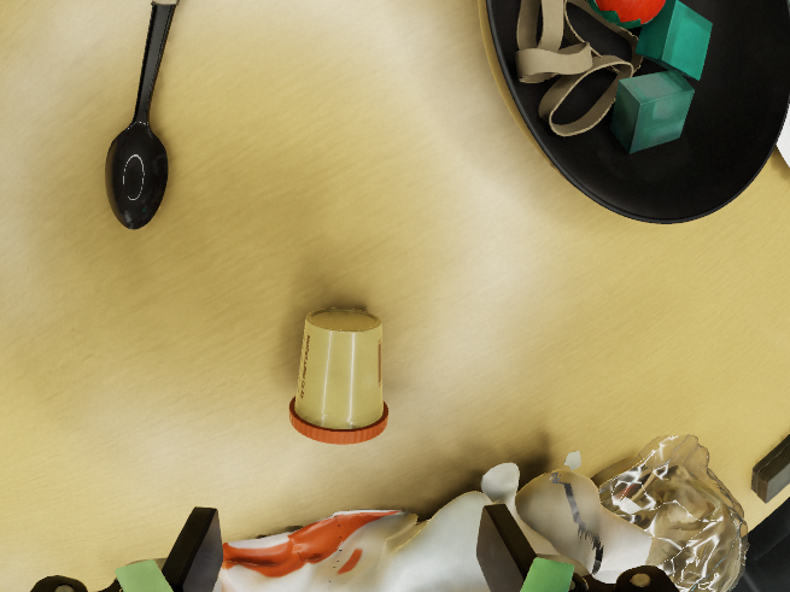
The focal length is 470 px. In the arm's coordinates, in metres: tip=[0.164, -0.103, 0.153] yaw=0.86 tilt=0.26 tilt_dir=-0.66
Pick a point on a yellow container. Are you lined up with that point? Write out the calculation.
Yellow container: at (328, 351)
Where the gripper would land: (342, 390)
Gap right in the picture ≈ -0.007 m
Gap up in the picture ≈ 0.017 m
Picture right, in the arm's axes = (cos(yaw), sin(yaw)) = (cos(0.86), sin(0.86)) = (0.652, 0.758)
Picture up, in the arm's axes = (-sin(yaw), cos(yaw)) = (-0.758, 0.652)
Move = gap right × picture right + gap up × picture up = -0.007 × (0.652, 0.758) + 0.017 × (-0.758, 0.652) = (-0.017, 0.006) m
New position = tip + move = (0.164, -0.103) + (-0.017, 0.006) = (0.147, -0.097) m
Distance to move = √((-0.017)² + 0.006²) = 0.018 m
Lined up (within 0.02 m)? 0.018 < 0.02, so yes
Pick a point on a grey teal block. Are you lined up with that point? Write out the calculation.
Grey teal block: at (644, 115)
Where the gripper would land: (342, 390)
Gap right in the picture ≈ 0.134 m
Gap up in the picture ≈ 0.128 m
Picture right, in the arm's axes = (cos(yaw), sin(yaw)) = (cos(0.86), sin(0.86)) = (0.652, 0.758)
Picture up, in the arm's axes = (-sin(yaw), cos(yaw)) = (-0.758, 0.652)
Move = gap right × picture right + gap up × picture up = 0.134 × (0.652, 0.758) + 0.128 × (-0.758, 0.652) = (-0.010, 0.185) m
New position = tip + move = (0.164, -0.103) + (-0.010, 0.185) = (0.154, 0.082) m
Distance to move = √((-0.010)² + 0.185²) = 0.185 m
Lined up (within 0.02 m)? 0.185 ≥ 0.02, so no
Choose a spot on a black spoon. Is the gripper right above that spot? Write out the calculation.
Black spoon: at (140, 160)
Where the gripper would land: (342, 390)
Gap right in the picture ≈ -0.095 m
Gap up in the picture ≈ 0.100 m
Picture right, in the arm's axes = (cos(yaw), sin(yaw)) = (cos(0.86), sin(0.86)) = (0.652, 0.758)
Picture up, in the arm's axes = (-sin(yaw), cos(yaw)) = (-0.758, 0.652)
Move = gap right × picture right + gap up × picture up = -0.095 × (0.652, 0.758) + 0.100 × (-0.758, 0.652) = (-0.138, -0.007) m
New position = tip + move = (0.164, -0.103) + (-0.138, -0.007) = (0.026, -0.110) m
Distance to move = √((-0.138)² + (-0.007)²) = 0.138 m
Lined up (within 0.02 m)? 0.138 ≥ 0.02, so no
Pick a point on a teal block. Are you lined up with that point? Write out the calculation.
Teal block: at (666, 37)
Where the gripper would land: (342, 390)
Gap right in the picture ≈ 0.150 m
Gap up in the picture ≈ 0.166 m
Picture right, in the arm's axes = (cos(yaw), sin(yaw)) = (cos(0.86), sin(0.86)) = (0.652, 0.758)
Picture up, in the arm's axes = (-sin(yaw), cos(yaw)) = (-0.758, 0.652)
Move = gap right × picture right + gap up × picture up = 0.150 × (0.652, 0.758) + 0.166 × (-0.758, 0.652) = (-0.028, 0.222) m
New position = tip + move = (0.164, -0.103) + (-0.028, 0.222) = (0.136, 0.119) m
Distance to move = √((-0.028)² + 0.222²) = 0.224 m
Lined up (within 0.02 m)? 0.224 ≥ 0.02, so no
